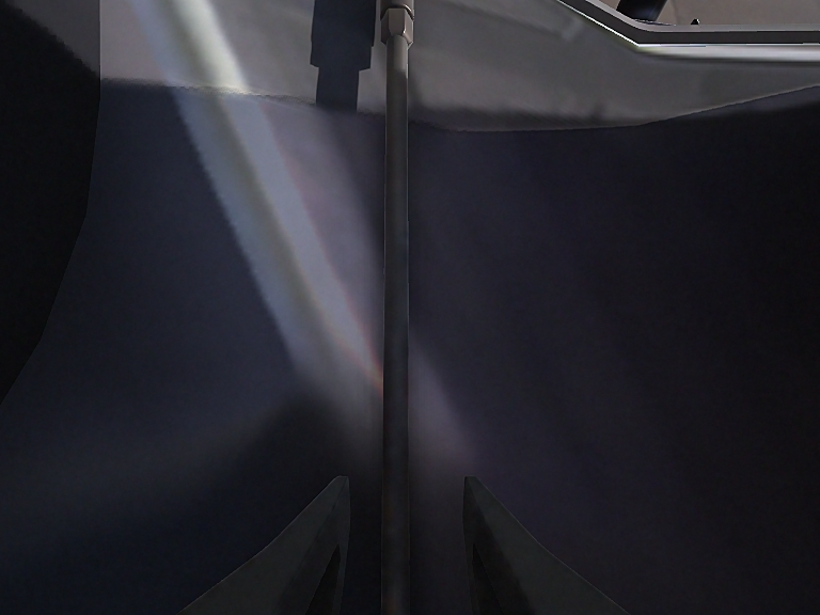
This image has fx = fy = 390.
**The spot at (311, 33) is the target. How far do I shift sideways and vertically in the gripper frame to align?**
4 centimeters to the left, 13 centimeters up

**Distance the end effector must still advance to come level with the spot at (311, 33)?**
9 centimeters

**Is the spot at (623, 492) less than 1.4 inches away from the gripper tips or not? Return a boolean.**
false

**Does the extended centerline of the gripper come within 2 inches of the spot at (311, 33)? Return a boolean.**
false

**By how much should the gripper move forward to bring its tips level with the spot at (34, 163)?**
3 centimeters

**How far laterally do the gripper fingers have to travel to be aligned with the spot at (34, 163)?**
10 centimeters to the left

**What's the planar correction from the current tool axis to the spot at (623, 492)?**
8 centimeters to the right, 3 centimeters down

